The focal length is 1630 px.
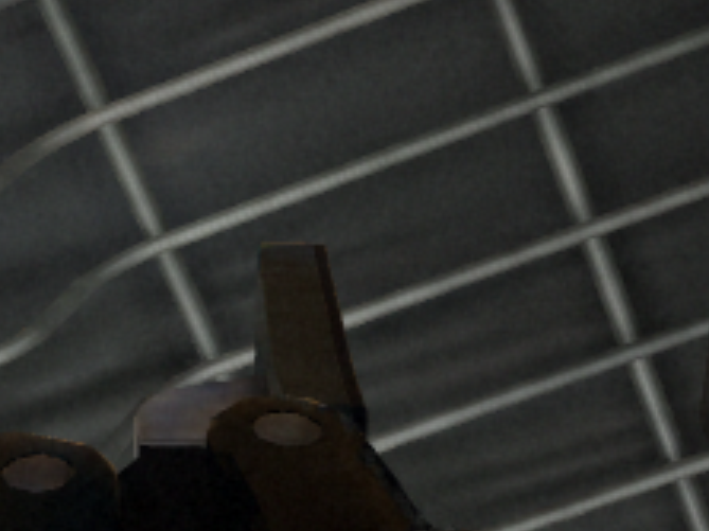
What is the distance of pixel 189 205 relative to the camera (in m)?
0.354

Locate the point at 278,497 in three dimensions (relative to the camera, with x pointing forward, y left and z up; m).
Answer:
(0.113, 0.005, -0.016)

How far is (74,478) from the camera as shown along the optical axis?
0.376 feet

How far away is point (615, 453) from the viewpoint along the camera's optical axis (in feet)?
1.224

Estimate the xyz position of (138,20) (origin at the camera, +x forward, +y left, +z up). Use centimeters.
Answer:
(33.9, 4.5, 5.2)

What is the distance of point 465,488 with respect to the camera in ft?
1.239

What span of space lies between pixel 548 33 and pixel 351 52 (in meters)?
0.041

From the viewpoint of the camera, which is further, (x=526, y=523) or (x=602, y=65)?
(x=526, y=523)

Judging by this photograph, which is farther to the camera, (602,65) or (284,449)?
(602,65)

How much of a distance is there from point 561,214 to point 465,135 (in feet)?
0.108

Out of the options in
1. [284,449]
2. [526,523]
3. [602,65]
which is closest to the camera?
[284,449]

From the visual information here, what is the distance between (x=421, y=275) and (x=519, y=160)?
0.110 ft

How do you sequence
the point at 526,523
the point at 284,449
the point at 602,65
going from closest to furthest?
the point at 284,449 → the point at 602,65 → the point at 526,523

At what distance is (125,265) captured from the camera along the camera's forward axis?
0.337 m

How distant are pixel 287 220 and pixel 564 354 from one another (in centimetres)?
6.8

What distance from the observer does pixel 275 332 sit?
14.4cm

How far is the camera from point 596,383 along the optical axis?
36.7 centimetres

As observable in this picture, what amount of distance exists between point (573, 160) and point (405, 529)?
0.779 ft

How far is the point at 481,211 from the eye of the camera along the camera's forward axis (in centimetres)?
35.3

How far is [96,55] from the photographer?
0.342 m

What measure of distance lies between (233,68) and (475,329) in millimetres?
83

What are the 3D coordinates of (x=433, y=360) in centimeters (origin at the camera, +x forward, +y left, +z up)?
(36.6, -1.8, -2.1)
